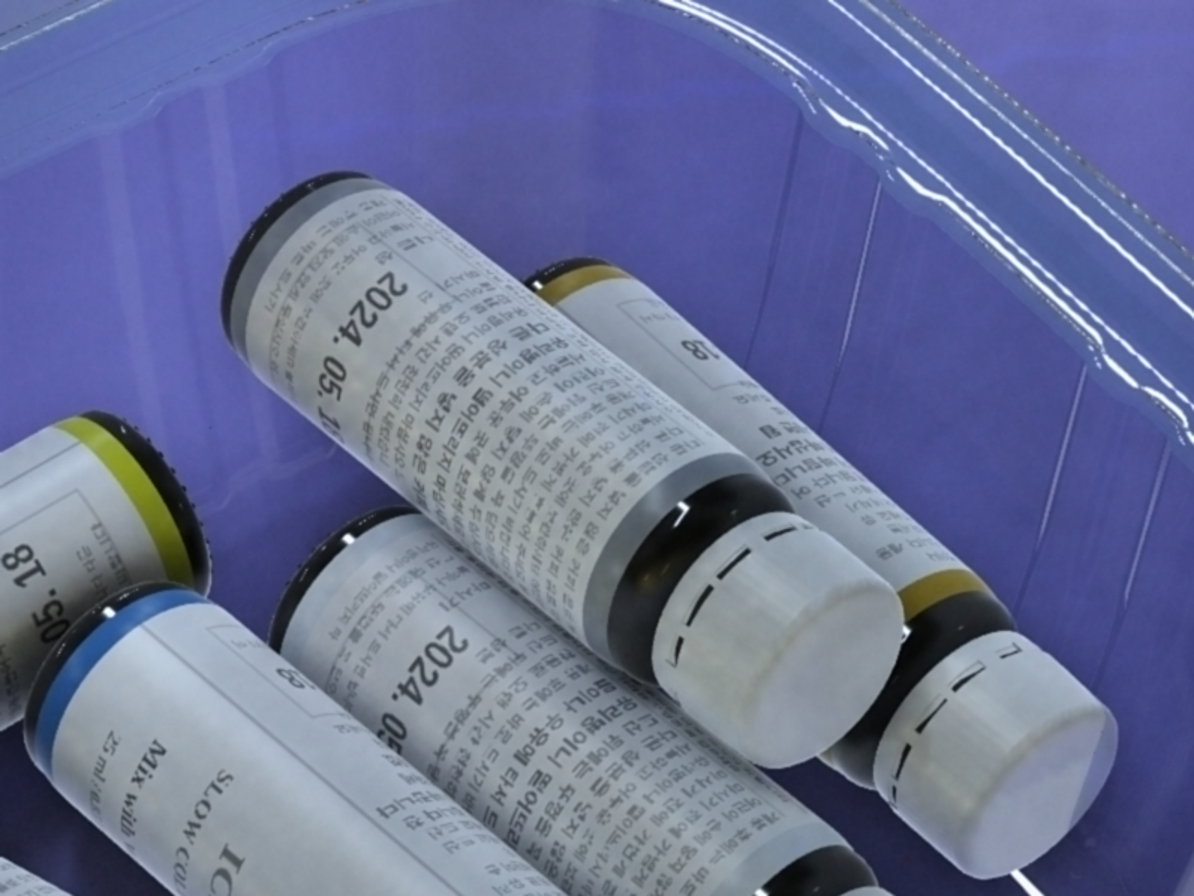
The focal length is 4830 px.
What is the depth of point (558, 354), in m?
0.463
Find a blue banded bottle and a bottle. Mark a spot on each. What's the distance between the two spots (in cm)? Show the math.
Blue banded bottle: at (214, 707), depth ≈ 45.1 cm
Bottle: at (559, 520), depth ≈ 45.3 cm
Offset across the image ≈ 3.7 cm
Depth offset = 45.3 − 45.1 = 0.2 cm
Total distance = √(offset across the image² + depth offset²) = √(3.7² + 0.2²) = 3.7 cm
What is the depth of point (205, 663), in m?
0.455
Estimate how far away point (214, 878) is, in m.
0.447
